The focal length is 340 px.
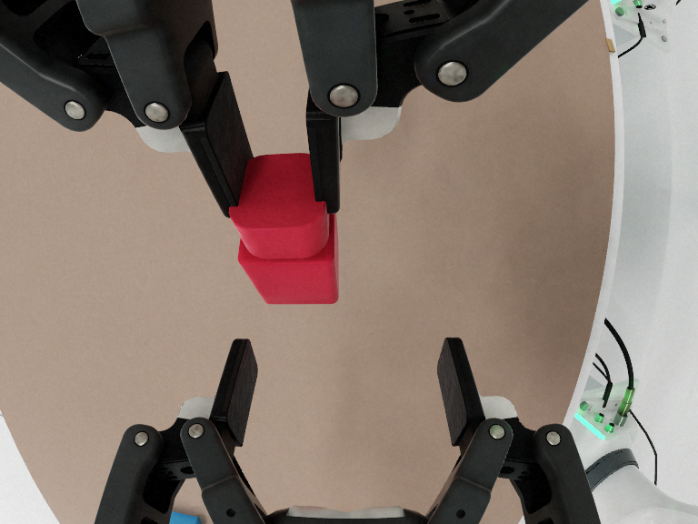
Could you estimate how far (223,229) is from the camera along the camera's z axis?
256 millimetres

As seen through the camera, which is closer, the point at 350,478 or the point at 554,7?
the point at 554,7

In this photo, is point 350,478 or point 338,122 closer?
point 338,122

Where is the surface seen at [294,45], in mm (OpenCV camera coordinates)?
(-44, -174, 231)

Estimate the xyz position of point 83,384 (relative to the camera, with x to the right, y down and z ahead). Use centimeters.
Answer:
(-29.9, 13.7, 27.9)

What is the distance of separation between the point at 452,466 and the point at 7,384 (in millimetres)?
601

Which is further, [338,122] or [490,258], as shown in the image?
[490,258]

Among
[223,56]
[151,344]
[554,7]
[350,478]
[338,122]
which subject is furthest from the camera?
[350,478]

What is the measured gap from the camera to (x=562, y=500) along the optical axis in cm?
6.4

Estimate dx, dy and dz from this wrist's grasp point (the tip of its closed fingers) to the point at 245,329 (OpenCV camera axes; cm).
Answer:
(-8.6, 2.5, 13.2)

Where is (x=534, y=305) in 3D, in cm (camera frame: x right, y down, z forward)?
(17.0, 3.9, 27.5)

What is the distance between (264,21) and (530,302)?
1.107ft

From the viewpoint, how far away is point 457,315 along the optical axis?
0.897 ft

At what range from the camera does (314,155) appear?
71 millimetres

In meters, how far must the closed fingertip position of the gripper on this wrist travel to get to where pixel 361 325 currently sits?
0.14

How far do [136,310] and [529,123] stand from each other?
0.39m

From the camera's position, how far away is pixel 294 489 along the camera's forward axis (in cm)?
30.5

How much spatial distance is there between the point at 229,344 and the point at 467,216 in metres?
0.23

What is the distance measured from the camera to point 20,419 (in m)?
0.29

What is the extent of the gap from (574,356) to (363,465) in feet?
0.81

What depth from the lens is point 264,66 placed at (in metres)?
0.23

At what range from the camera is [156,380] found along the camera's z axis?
0.28 metres

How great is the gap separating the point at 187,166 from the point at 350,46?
244 mm

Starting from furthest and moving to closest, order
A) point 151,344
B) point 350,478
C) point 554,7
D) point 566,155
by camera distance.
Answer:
point 350,478 > point 151,344 > point 566,155 > point 554,7

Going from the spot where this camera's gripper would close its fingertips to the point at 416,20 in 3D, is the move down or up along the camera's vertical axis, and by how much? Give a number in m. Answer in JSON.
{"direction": "up", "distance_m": 0.074}

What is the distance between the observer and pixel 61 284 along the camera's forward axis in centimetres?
25.9

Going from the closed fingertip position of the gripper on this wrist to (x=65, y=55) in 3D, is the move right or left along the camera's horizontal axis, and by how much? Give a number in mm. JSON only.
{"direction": "left", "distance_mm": 63}
